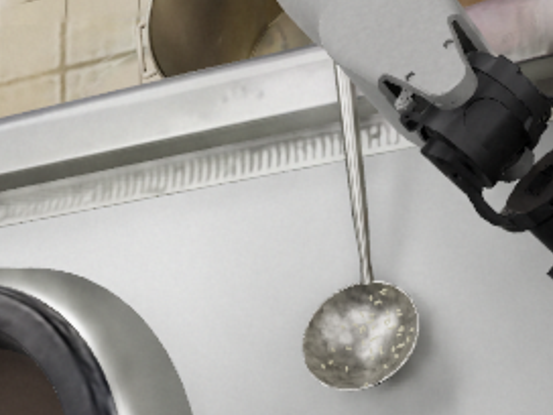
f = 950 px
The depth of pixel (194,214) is 1152 millimeters.
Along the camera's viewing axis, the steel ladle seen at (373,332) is 1009 millimeters out.
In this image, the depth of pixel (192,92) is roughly 1114 millimeters.
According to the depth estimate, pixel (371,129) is 1069 millimeters from the camera.
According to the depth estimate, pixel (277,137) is 1121 millimeters from the camera.
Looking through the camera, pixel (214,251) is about 1127 millimeters away.
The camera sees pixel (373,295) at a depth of 1011 millimeters.
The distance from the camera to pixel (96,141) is 1161 millimeters.
